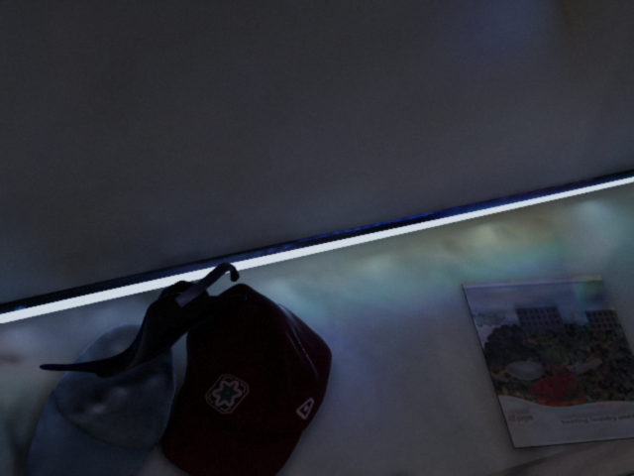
(1) In terms of distance from the camera, does the printed paper near (550, 349) exceed the surface at (166, 64)? Answer yes or no.
Solution: Yes.
(2) In terms of distance from the camera, does the surface at (519, 272) exceed the dark red cap near (250, 378)? Answer yes or no.
Solution: Yes.
(3) Give me the direct distance from the printed paper near (550, 349) to the black cap near (156, 337). Round it. Say it as you would aloud.
Solution: Fifty-six centimetres.
(4) How far away does the black cap near (156, 337) sit from the point where this was shot? Round it. Say it as you would aloud.
Solution: One hundred fifty-six centimetres.
(5) I want to know how far the surface at (51, 328) is from the camera. Round it. Say it as you would aloud.
Solution: One hundred sixty-five centimetres.
(6) Does the gap between the lens and the surface at (360, 123) exceed 230 centimetres? Answer yes or no.
Solution: No.
